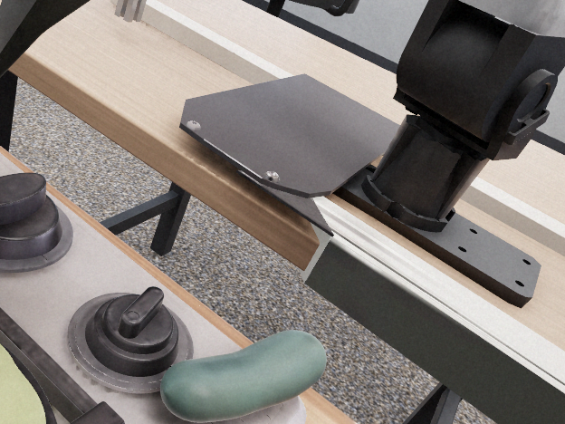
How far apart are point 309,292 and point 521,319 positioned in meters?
0.87

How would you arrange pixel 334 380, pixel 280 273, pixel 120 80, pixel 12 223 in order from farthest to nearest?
pixel 280 273
pixel 334 380
pixel 120 80
pixel 12 223

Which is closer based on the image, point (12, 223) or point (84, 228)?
point (12, 223)

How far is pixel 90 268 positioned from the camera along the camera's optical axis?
21.8 centimetres

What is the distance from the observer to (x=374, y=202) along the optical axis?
0.40 meters

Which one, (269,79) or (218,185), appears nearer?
(218,185)

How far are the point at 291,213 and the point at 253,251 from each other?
0.92 m

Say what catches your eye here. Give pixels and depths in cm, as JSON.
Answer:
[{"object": "green cucumber", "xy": [239, 388], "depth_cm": 17.2}, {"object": "knob", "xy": [147, 324], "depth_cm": 18.7}]

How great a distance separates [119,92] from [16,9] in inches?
10.75

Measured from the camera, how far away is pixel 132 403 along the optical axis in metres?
0.17

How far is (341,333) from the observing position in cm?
114.7

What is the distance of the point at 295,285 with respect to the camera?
4.002 ft

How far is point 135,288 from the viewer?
0.721 ft

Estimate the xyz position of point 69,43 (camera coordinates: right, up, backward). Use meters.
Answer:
(-0.196, 0.154, -0.458)

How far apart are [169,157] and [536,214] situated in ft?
1.05

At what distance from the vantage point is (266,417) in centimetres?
19.6

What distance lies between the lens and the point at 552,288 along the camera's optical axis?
0.42 metres

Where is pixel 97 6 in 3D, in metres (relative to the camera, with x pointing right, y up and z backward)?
(-0.215, 0.237, -0.583)
